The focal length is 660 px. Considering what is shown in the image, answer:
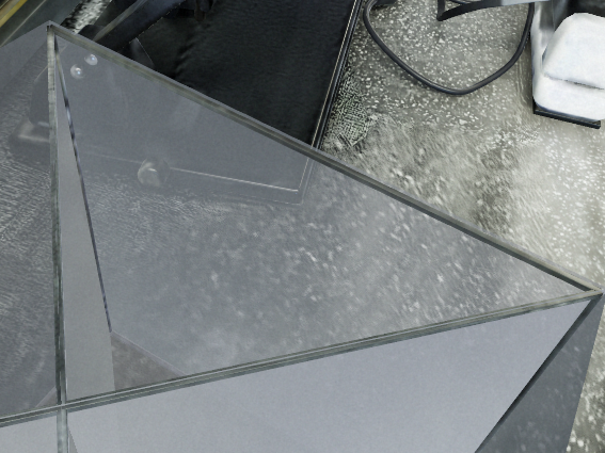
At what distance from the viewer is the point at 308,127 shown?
0.36 meters

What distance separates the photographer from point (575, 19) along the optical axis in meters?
0.38

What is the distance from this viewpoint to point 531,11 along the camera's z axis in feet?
1.44

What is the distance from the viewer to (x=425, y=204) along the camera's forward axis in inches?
5.68

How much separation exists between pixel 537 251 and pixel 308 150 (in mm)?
231

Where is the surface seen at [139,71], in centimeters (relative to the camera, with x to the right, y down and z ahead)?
(-4.0, -3.9, 16.3)

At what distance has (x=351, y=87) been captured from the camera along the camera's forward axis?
41.3 centimetres

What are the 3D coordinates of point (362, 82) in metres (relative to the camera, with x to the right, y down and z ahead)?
(0.040, -0.094, 0.418)

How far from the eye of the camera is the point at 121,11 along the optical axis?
406mm

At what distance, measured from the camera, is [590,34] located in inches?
14.67

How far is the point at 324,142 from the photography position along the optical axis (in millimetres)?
379

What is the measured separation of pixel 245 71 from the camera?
1.251 ft

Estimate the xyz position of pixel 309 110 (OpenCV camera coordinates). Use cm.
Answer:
(0.5, -6.6, 36.7)
